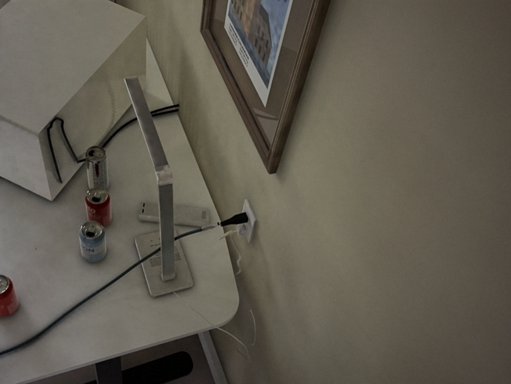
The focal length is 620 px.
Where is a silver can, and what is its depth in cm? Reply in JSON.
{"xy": [100, 174], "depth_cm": 172.7}
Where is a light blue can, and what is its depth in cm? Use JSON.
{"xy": [94, 241], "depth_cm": 158.5}
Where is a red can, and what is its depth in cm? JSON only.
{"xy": [95, 211], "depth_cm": 165.8}
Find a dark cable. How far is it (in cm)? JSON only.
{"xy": [94, 294], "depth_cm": 159.2}
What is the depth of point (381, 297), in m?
1.028
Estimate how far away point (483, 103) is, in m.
0.704
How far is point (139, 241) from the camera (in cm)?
170.9
